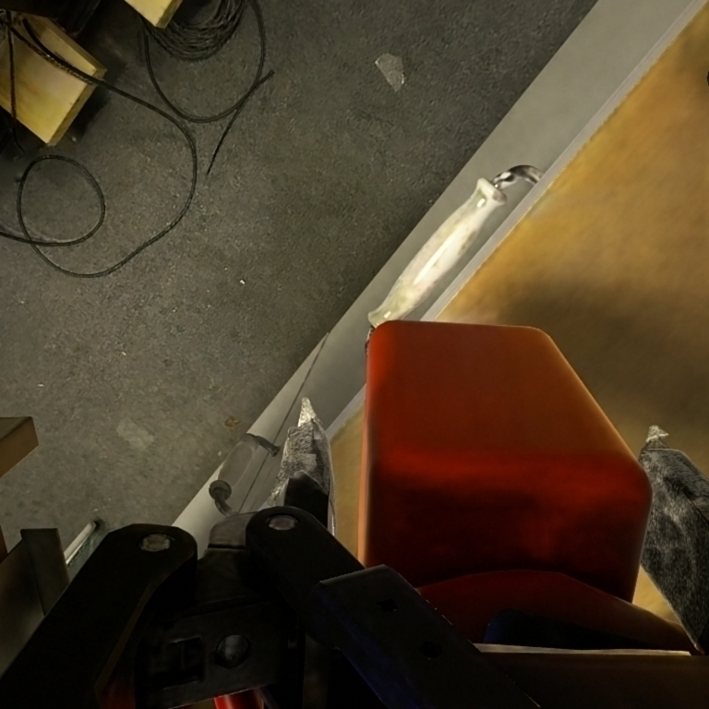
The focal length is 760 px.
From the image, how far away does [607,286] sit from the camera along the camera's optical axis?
320 mm

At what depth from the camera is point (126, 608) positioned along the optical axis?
9.6 centimetres

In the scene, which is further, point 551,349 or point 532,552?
point 551,349

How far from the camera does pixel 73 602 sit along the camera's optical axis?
9.6 cm

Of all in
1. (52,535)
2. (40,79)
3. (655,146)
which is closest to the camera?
(52,535)

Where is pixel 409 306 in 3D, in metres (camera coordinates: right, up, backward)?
(0.030, 0.026, -0.417)

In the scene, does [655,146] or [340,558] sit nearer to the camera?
[340,558]

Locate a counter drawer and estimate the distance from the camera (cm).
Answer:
(427, 260), 40.5 cm

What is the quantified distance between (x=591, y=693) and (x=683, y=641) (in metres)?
0.063

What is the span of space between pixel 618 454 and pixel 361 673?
83 mm

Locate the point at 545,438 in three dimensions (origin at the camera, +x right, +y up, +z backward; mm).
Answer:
(39, -17, -155)

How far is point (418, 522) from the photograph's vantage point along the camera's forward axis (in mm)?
146

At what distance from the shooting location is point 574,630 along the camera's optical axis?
125 millimetres

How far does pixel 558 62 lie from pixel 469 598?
2.898 ft

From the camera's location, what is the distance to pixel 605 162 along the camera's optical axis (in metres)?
0.304

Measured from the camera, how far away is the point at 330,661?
94 mm

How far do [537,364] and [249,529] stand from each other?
106 mm

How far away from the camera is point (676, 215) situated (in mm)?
308
